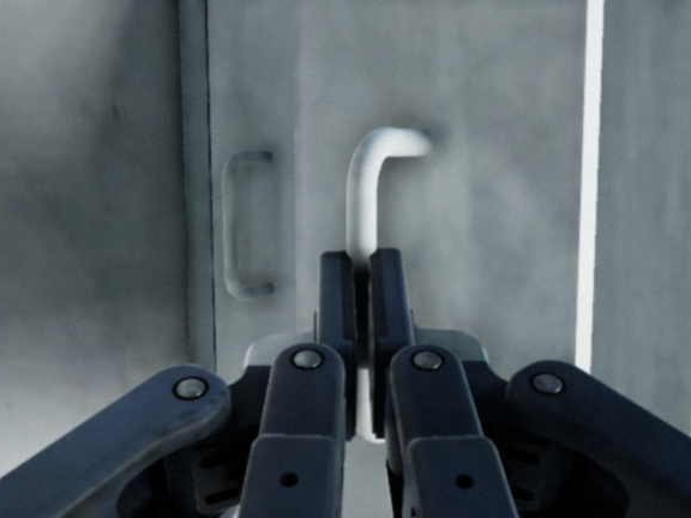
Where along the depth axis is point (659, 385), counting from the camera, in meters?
Roughly 0.39 m
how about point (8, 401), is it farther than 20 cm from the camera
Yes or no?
Yes
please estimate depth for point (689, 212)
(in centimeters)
Roughly 38 cm
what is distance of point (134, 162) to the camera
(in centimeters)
Roughly 39 cm
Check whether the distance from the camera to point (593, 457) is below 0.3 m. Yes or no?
Yes
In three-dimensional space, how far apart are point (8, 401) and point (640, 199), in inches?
Roughly 12 in
